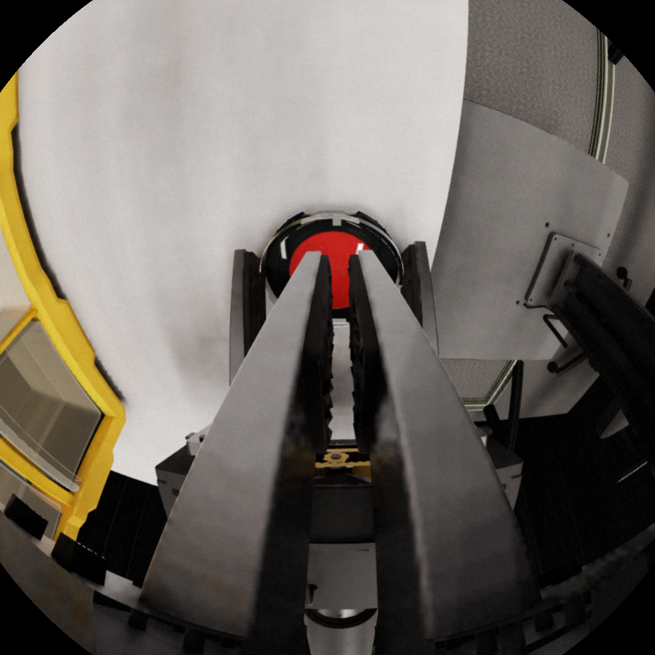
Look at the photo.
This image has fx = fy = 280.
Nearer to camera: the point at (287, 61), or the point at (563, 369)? Of the point at (287, 61) and the point at (563, 369), the camera is closer to the point at (287, 61).
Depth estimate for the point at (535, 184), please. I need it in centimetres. The range from the camera to the point at (535, 184) is 35.4 centimetres.
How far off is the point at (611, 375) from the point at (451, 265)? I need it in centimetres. The distance separating the point at (451, 265) and the point at (611, 375) is roughly 36.7 centimetres.
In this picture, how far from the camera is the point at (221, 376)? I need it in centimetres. The distance from the camera to the point at (221, 376) is 18.0 centimetres.
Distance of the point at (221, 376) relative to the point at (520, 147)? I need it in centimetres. The segment joining the point at (520, 147) and the point at (221, 376) has a length of 54.1 centimetres.
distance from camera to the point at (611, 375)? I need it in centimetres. The distance between the lens and the point at (611, 375) is 28.6 centimetres.
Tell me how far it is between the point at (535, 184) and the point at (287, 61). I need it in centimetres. Between the point at (535, 184) and the point at (287, 61), the distance is 50.7 centimetres.
